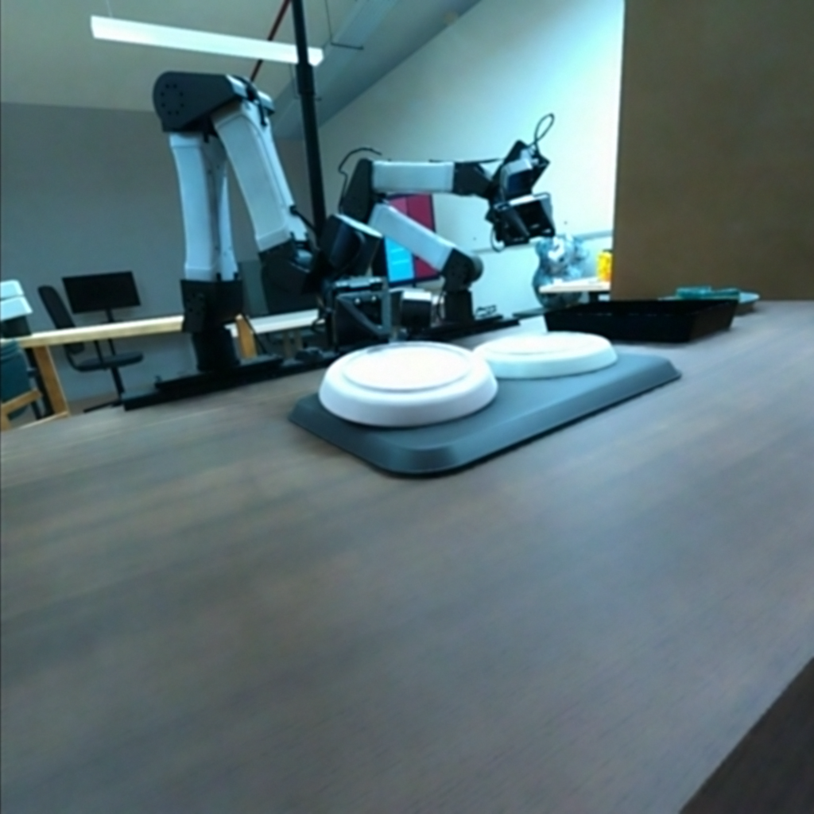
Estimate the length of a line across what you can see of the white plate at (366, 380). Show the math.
Physical size ≈ 17.2 cm
Opposite edges: (322, 384), (496, 384)
Apparent size = 496 - 322 = 174 px
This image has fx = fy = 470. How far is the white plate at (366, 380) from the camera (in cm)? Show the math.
Distance = focal length * physical size / apparent size = 470 * 17.2 / 174 = 46.5 cm
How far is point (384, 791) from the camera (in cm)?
14.6
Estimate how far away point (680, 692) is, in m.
0.17
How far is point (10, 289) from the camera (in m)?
1.23
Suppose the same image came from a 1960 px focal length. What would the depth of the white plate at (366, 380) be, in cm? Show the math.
Distance = focal length * physical size / apparent size = 1960 * 17.2 / 174 = 193.7 cm
